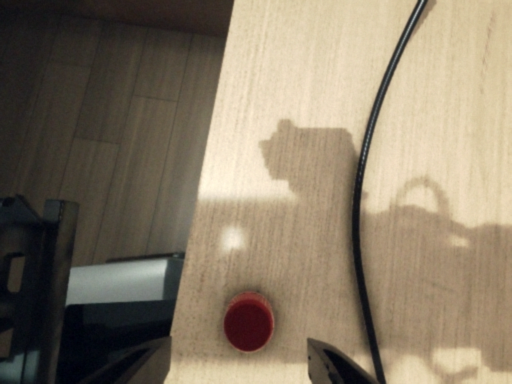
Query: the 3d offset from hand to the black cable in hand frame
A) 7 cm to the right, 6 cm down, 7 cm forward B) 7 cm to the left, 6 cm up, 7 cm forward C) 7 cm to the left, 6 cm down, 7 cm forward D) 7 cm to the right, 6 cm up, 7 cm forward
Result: D
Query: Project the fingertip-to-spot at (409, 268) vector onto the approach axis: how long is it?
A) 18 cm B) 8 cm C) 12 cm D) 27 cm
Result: B
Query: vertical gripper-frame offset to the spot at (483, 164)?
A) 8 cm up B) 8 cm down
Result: A
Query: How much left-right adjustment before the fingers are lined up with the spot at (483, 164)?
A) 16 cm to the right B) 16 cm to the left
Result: A
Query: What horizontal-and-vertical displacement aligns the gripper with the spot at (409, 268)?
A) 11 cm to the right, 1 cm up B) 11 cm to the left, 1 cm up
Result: A
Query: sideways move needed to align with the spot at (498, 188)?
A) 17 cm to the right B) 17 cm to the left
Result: A
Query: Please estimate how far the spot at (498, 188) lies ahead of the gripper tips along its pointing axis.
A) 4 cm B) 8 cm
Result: B
